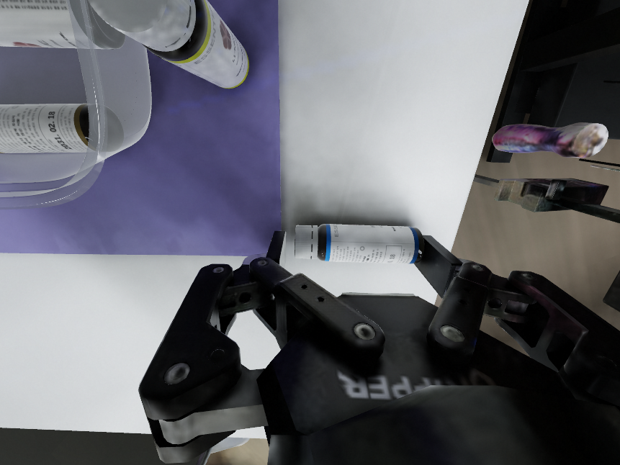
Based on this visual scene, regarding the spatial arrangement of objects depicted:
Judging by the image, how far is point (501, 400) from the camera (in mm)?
35

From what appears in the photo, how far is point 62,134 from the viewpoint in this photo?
0.364ft

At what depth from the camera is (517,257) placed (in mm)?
1039

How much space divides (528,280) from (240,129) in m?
0.160

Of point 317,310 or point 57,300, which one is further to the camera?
point 57,300

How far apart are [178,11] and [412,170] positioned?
0.135 metres

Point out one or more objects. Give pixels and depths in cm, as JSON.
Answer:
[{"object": "small bottle", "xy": [369, 243], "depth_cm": 14.4}]

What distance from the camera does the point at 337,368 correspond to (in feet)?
0.222

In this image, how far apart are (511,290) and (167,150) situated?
192 millimetres

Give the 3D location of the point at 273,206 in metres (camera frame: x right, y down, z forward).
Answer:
(-0.024, -0.018, 0.154)

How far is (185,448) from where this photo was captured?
66 mm

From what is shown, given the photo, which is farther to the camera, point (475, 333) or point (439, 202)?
point (439, 202)

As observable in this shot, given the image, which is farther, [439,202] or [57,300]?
[57,300]

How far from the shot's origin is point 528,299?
0.350 feet

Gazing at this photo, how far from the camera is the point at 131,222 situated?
0.517 feet

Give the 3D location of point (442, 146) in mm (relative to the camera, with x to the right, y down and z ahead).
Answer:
(80, -54, 143)

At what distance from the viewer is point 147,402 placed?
2.27 inches

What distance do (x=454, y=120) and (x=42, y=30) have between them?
20.6cm
